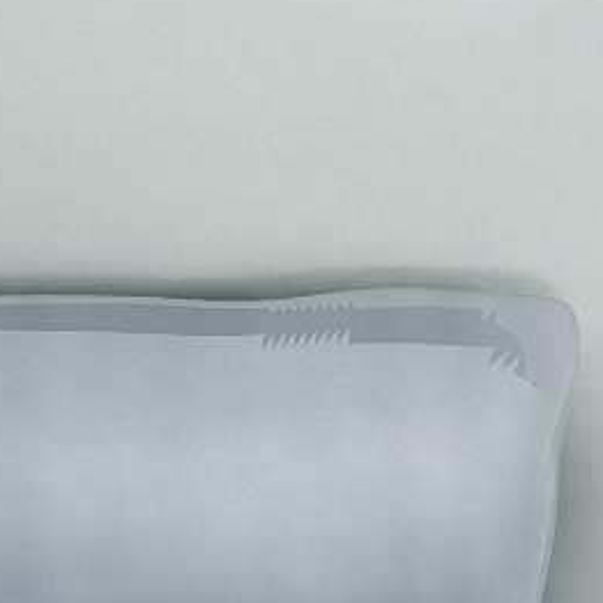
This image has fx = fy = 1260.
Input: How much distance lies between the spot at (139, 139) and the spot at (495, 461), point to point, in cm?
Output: 5.0 cm
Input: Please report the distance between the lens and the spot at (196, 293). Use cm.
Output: 14.1 cm
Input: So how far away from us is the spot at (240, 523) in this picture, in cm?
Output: 12.7 cm
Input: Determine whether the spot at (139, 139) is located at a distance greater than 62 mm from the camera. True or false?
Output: True
